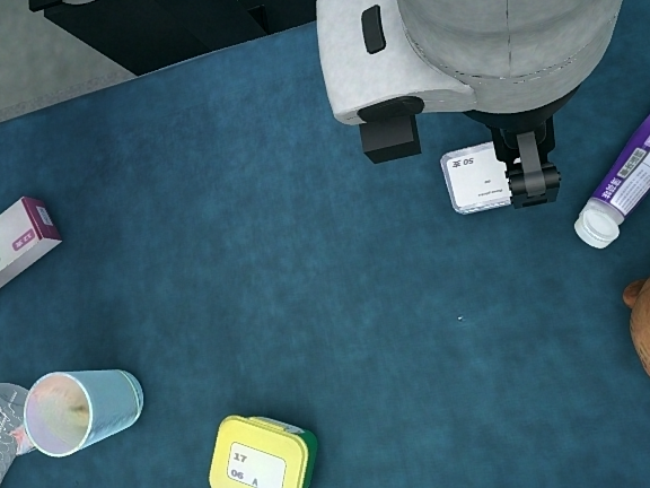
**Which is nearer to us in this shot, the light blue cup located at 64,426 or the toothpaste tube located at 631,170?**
The toothpaste tube is closer to the camera.

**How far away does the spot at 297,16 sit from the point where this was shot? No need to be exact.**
Close to 145 cm.

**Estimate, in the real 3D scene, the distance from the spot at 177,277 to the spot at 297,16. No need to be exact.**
About 94 cm apart.

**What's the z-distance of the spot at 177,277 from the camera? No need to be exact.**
Somewhere near 69 cm.

